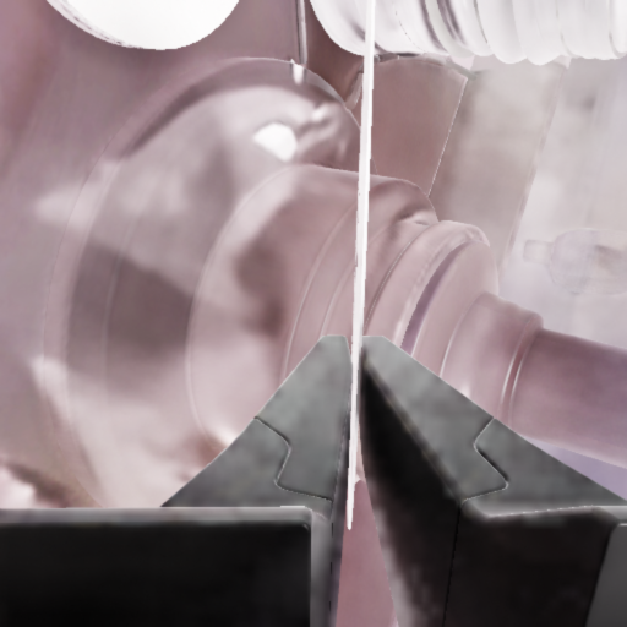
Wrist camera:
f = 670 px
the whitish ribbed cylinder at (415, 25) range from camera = 34 centimeters
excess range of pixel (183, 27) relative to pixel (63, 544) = 24 centimeters
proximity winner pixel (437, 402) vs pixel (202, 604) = pixel (202, 604)
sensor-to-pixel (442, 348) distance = 28 centimeters
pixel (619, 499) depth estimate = 6 centimeters
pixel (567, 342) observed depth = 28 centimeters
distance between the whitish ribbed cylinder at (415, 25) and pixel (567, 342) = 18 centimeters
